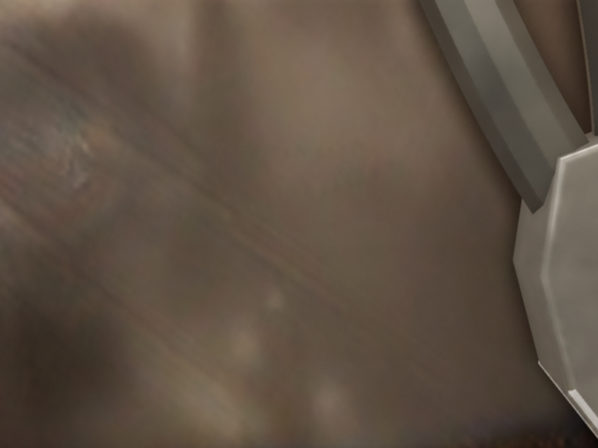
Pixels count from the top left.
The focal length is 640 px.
How far is the point at (457,14) from where the picture was taken?
Somewhere near 7.0 centimetres.

What depth does the camera see the point at (589,258) at?
Roughly 7.2 centimetres from the viewpoint.

I want to know how far the point at (555,108) is from the camera.
Roughly 7.1 centimetres from the viewpoint.

What's the straight distance from the point at (555,108) over to the point at (549,248)?
1.5 centimetres or so.

I need to know: is the point at (498,130) over 6 centimetres from the camera?
Yes

How far is the point at (577,296) from me, looking through this camera?
Approximately 7.2 centimetres.

Let me know the depth of the point at (593,414).
I'd estimate 7.4 centimetres.

the depth at the point at (549,248)?
The point at (549,248) sits about 7.2 centimetres away.

